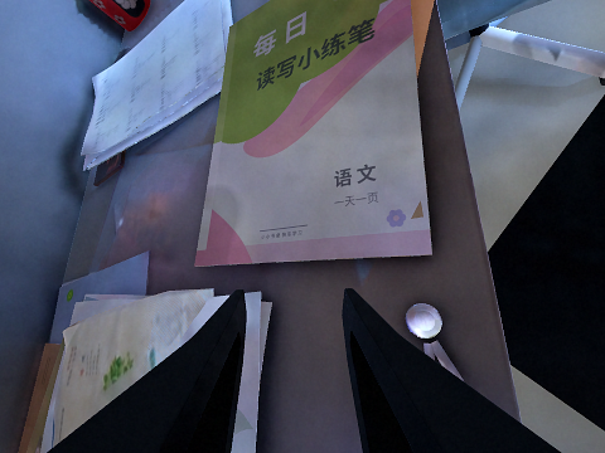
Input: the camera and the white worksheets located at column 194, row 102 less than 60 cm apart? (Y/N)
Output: Y
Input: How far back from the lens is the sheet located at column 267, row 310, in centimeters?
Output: 23.0 cm
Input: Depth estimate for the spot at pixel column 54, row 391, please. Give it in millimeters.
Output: 339 mm
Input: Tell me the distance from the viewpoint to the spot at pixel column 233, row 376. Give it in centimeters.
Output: 9.2 cm
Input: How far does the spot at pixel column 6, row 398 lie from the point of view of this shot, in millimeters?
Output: 377 mm
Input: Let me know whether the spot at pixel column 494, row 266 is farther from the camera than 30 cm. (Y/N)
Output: Y
